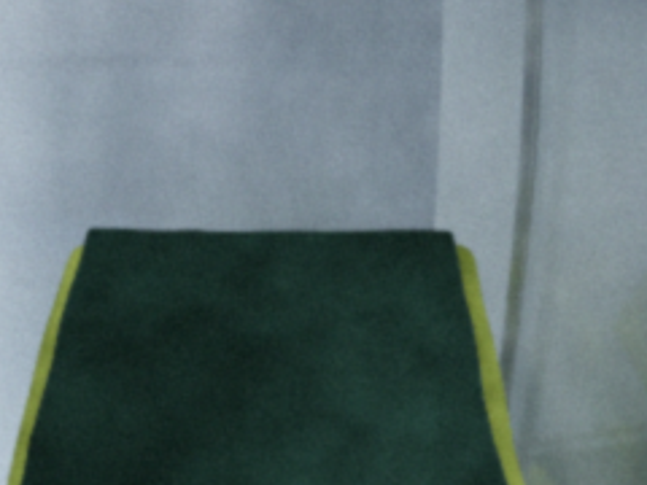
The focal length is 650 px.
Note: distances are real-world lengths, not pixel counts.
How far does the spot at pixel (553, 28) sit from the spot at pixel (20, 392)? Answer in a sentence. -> I'd say 18 centimetres.
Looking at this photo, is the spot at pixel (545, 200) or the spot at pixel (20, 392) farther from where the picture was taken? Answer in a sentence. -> It would be the spot at pixel (20, 392).
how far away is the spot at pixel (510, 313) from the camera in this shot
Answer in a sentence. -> I'd estimate 13 centimetres.
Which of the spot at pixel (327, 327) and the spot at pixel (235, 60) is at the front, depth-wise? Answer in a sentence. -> The nearer one is the spot at pixel (327, 327).
